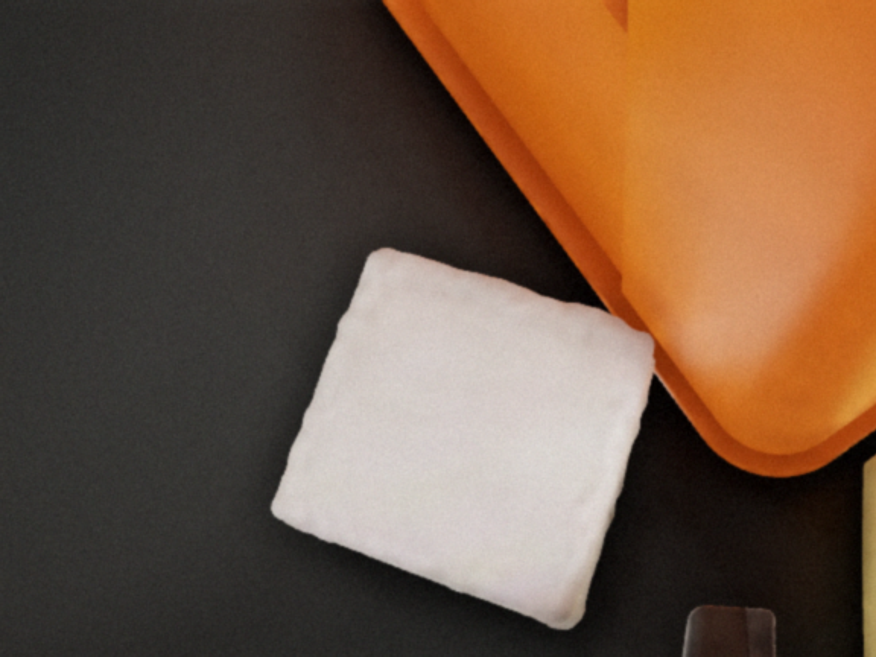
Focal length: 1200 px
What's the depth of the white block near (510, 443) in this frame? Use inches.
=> 5
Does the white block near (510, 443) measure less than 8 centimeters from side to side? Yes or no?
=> yes
